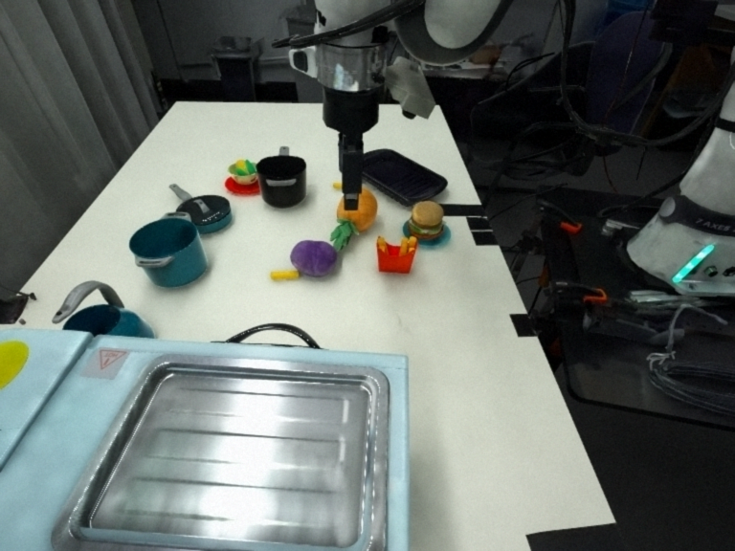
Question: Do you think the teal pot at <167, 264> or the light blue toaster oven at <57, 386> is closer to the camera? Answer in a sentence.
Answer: The light blue toaster oven is closer.

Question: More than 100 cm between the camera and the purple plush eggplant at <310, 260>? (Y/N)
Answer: N

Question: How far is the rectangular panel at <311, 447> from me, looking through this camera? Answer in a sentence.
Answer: I'd say 31.1 cm.

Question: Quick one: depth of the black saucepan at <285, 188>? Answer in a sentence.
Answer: It's about 83.9 cm away.

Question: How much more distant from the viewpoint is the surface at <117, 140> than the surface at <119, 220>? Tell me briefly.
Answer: About 50.3 cm.

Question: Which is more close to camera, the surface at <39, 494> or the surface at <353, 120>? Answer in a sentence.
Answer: The surface at <39, 494> is closer to the camera.

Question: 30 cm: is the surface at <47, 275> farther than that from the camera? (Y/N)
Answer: Y

